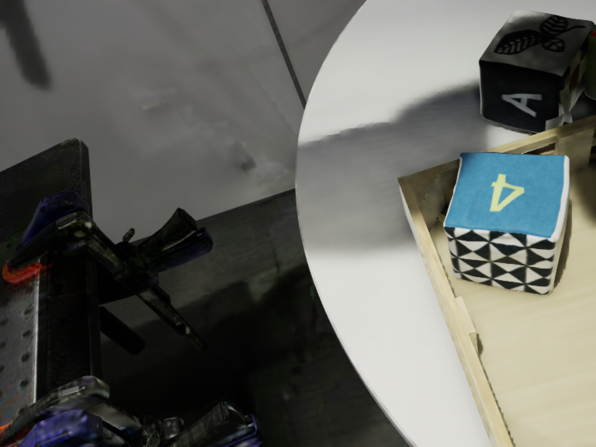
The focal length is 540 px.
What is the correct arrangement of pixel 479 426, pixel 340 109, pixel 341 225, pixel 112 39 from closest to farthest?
pixel 479 426 < pixel 341 225 < pixel 340 109 < pixel 112 39

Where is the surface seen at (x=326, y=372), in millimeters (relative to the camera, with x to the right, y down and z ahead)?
(65, 344, 1242)

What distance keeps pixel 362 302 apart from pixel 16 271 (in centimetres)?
33.7

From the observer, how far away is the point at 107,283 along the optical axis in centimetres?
57.5

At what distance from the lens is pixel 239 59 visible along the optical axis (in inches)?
48.96

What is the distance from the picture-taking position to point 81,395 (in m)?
0.393

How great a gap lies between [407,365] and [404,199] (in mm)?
140

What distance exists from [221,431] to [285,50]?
99.0 centimetres

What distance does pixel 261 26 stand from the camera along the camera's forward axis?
1190 millimetres

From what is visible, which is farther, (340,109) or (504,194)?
(340,109)

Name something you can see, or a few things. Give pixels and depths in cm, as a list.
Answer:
- square toy [482,224]: 38.9 cm

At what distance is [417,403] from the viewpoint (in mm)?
413

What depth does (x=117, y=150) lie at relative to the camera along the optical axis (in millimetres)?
1390

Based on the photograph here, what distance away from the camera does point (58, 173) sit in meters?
0.646

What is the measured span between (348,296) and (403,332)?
6.1 centimetres

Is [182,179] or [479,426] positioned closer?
[479,426]

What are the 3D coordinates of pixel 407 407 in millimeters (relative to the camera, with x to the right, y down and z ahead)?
(84, 141, 413)

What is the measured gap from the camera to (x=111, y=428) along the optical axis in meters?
0.664
